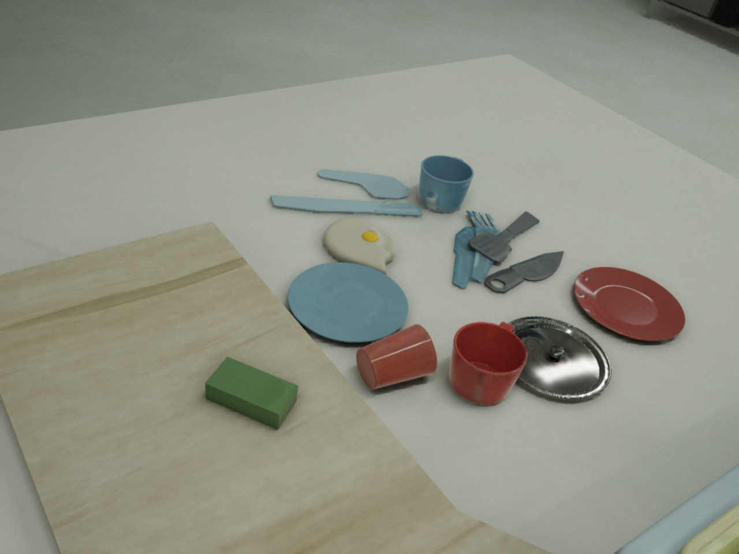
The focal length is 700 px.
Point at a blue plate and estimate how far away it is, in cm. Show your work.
Location: (364, 303)
Edges: (288, 290), (407, 314)
Size in the image = sqrt((407 - 288)^2 + (314 - 290)^2) = 121 px
Real size: about 10.5 cm
Distance = focal length * real size / size in the image = 700 * 10.5 / 121 = 60.7 cm
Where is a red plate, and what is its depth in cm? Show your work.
Location: (626, 311)
Edges: (575, 280), (683, 327)
Size in the image = sqrt((683 - 575)^2 + (327 - 280)^2) = 118 px
Real size: about 10.5 cm
Distance = focal length * real size / size in the image = 700 * 10.5 / 118 = 62.3 cm
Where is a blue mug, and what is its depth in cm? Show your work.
Location: (437, 171)
Edges: (419, 180), (469, 186)
Size in the image = sqrt((469 - 419)^2 + (186 - 180)^2) = 50 px
Real size: about 5.3 cm
Distance = focal length * real size / size in the image = 700 * 5.3 / 50 = 74.2 cm
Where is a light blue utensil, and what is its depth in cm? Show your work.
Location: (370, 185)
Edges: (321, 178), (409, 191)
Size in the image = sqrt((409 - 321)^2 + (191 - 178)^2) = 89 px
Real size: about 9.9 cm
Distance = focal length * real size / size in the image = 700 * 9.9 / 89 = 77.9 cm
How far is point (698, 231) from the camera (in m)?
0.801
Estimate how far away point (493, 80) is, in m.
1.072
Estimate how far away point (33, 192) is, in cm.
68.1
